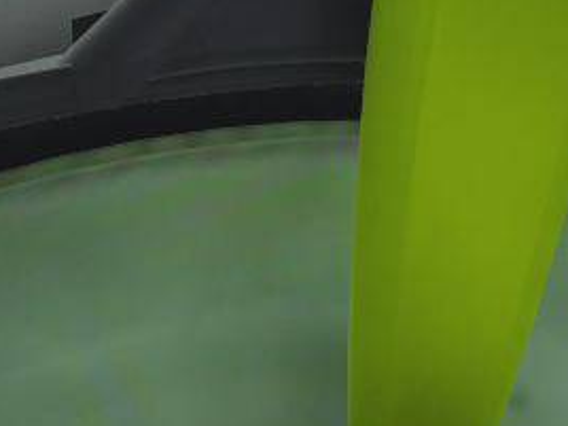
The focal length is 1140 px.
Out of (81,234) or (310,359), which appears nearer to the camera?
(81,234)

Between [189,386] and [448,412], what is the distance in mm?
39

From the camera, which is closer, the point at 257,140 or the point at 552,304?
the point at 257,140

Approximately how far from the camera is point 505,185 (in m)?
0.068

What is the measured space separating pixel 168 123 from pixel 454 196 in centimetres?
4.2

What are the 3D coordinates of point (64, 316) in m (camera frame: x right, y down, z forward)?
(-0.020, 0.010, 0.107)

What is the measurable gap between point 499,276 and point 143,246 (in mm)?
37

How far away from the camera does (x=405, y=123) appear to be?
0.207ft

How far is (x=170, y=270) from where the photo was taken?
105 millimetres

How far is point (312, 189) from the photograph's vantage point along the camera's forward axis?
0.096 meters

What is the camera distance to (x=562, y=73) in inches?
2.44

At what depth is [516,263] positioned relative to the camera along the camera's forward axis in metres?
0.073

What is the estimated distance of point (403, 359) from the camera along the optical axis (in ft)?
0.256

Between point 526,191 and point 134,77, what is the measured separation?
0.024 metres

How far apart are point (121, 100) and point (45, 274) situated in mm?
37

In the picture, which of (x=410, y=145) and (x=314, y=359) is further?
(x=314, y=359)

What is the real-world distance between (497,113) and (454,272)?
13mm

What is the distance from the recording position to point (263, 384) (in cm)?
11.8

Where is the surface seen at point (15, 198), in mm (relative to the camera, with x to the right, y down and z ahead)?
(-20, -1, 87)

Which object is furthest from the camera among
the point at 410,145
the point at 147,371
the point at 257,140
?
the point at 147,371

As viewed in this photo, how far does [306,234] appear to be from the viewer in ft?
0.338

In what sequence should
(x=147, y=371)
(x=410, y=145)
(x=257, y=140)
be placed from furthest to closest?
(x=147, y=371), (x=257, y=140), (x=410, y=145)

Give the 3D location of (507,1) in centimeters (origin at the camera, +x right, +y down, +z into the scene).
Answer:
(1.1, -1.1, 5.8)
